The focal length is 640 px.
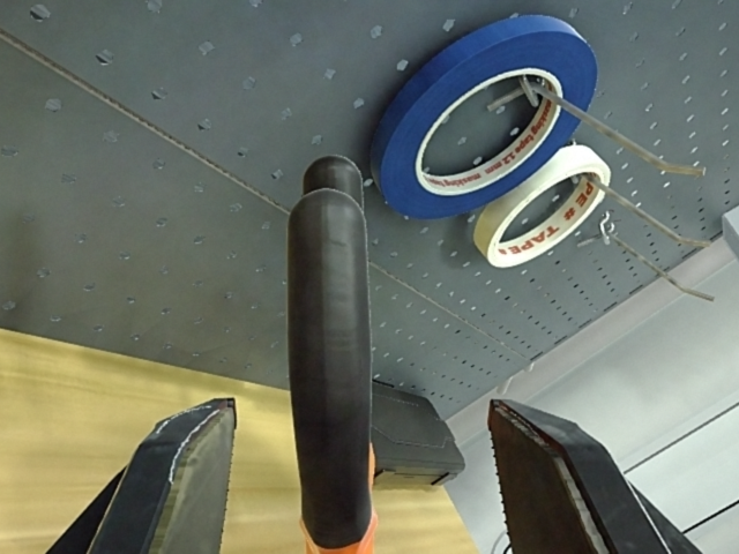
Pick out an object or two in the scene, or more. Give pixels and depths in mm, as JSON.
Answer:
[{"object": "metal peg hook", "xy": [649, 263], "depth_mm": 484}, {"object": "blue tape roll", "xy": [413, 192], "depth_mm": 331}, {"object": "white tape roll", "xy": [572, 164], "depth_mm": 370}]

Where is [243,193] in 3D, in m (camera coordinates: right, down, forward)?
(-0.059, -0.039, 0.297)

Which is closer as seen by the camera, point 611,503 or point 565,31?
point 611,503

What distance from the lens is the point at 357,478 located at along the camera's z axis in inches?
4.42

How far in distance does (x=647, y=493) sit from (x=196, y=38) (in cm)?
81.6

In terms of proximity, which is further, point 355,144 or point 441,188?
point 441,188

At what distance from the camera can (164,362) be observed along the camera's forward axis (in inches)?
14.97

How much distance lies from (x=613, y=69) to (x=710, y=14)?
59 millimetres

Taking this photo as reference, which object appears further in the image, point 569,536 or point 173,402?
point 173,402

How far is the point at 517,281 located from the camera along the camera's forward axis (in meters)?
0.524

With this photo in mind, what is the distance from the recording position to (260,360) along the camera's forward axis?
433 millimetres

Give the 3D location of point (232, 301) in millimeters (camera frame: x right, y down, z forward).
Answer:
(-78, 14, 363)

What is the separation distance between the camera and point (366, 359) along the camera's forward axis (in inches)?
4.08

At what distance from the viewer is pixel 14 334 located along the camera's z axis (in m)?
0.297

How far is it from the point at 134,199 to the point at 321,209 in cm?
19.6

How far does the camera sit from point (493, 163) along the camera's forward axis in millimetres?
357

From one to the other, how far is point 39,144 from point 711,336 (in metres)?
0.773

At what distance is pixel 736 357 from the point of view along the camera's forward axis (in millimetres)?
771
